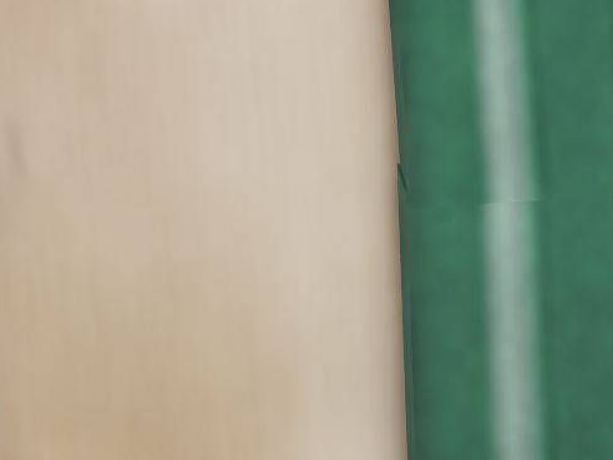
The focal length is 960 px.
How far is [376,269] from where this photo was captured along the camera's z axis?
6.30 inches

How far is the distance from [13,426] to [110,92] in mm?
58

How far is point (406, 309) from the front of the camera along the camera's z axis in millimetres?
155

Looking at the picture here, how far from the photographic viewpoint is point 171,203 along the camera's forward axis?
16.2cm

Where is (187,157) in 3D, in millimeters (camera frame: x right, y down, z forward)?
(-20, -12, 163)

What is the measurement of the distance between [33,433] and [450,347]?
0.070m

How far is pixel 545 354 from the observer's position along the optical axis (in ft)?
0.501

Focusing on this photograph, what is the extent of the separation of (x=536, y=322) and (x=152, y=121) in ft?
0.237

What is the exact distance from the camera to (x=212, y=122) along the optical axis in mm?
163

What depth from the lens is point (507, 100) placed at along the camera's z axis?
0.157 m

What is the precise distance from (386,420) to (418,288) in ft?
0.075

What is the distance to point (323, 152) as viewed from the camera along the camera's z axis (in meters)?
0.162

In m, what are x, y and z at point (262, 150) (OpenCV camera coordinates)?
(-0.007, -0.013, 0.163)

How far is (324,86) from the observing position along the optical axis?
0.163 meters

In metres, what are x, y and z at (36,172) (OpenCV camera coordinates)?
(-0.045, -0.010, 0.164)

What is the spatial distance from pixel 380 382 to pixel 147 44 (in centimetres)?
6.9

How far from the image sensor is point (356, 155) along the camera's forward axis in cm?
16.2
